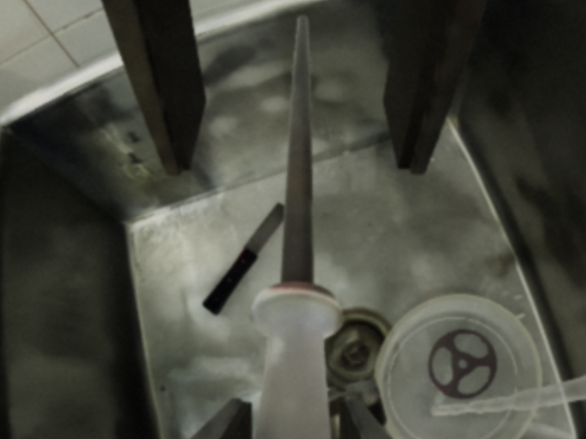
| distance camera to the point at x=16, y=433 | 31.1cm |
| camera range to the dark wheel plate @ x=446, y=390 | 51.8cm |
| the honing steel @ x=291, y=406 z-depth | 10.8cm |
